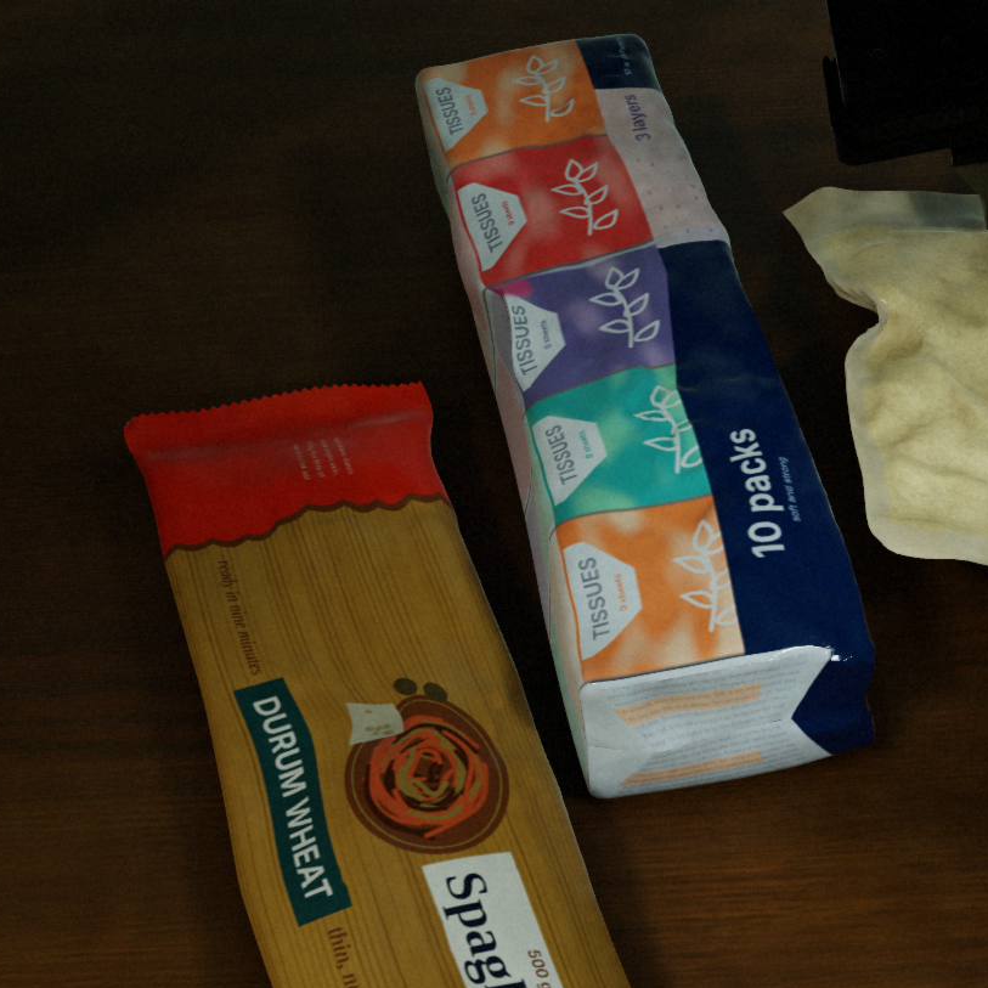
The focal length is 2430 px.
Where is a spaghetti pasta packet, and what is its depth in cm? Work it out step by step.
Location: (396, 822)
Edges: (234, 859), (543, 746)
Apparent size = √((543 - 234)² + (859 - 746)²) = 329 px
Actual size ≈ 8.1 cm
Distance from the camera = focal length × actual size / apparent size = 2430 × 8.1 / 329 = 59.8 cm
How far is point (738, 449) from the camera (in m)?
0.626
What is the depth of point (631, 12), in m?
0.895
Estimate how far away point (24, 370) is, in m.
0.756
